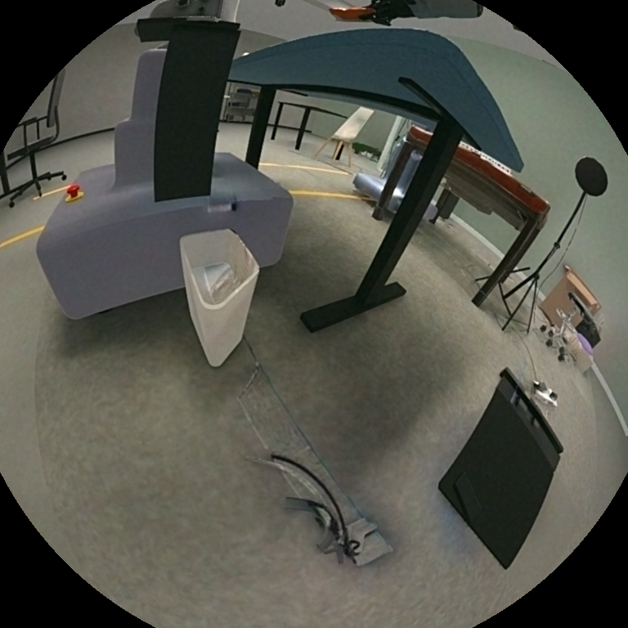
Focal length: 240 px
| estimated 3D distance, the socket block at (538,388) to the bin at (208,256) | 61.4 inches |
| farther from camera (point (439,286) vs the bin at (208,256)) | Point (439,286) |
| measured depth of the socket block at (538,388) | 32.7 inches |
